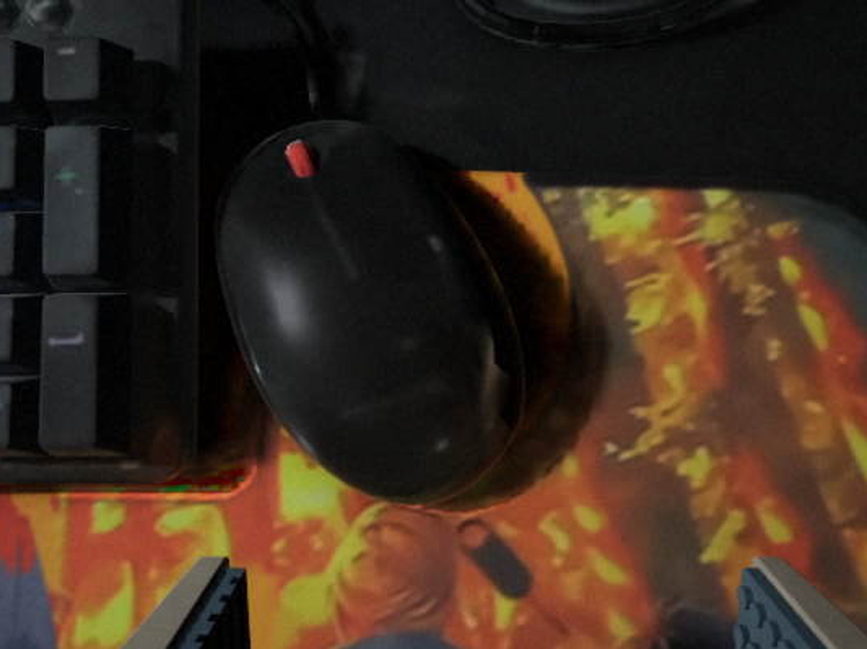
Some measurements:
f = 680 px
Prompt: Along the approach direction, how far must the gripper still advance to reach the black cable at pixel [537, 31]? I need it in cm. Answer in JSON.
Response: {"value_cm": 10.9}

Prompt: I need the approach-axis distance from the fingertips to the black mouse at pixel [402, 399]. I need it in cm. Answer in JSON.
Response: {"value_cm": 4.2}

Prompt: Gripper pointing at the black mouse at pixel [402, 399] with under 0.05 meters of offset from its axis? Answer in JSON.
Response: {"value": true}

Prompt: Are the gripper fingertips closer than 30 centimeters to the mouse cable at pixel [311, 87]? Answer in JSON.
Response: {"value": true}

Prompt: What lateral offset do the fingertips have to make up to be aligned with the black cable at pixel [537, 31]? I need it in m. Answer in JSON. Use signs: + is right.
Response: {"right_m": 0.019}

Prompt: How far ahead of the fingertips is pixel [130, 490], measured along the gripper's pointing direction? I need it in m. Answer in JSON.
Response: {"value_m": 0.061}

